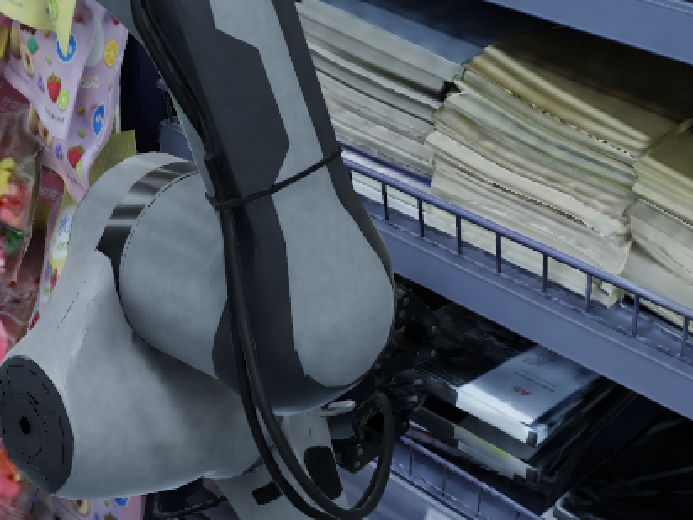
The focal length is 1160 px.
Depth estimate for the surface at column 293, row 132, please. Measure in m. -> 0.489 metres
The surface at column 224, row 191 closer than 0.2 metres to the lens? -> no
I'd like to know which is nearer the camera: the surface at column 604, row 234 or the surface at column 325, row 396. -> the surface at column 325, row 396
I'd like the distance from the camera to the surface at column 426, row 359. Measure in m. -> 0.788 metres
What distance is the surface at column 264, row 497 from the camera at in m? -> 0.657 metres
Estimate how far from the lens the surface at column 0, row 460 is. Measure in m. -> 1.126 metres
